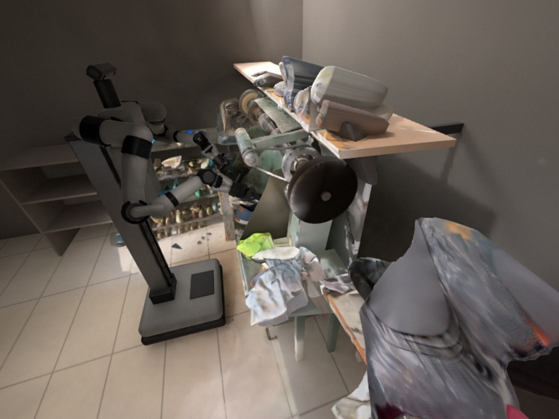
In this image, the depth of the dark round pulley near 311,212 is roughly 66.6cm.
Between the spot at pixel 216,324 and the green cloth rag near 249,250, the one that lies farther from the camera is the spot at pixel 216,324.
The spot at pixel 68,193 sits 187.4cm from the camera.
From where the picture was taken, the spot at pixel 380,369 is about 57.7cm away.
The distance between the lens and the spot at pixel 427,323 is 54.3cm.
Comparing the spot at pixel 223,212 with the spot at pixel 380,293, the nearer to the camera is the spot at pixel 380,293.
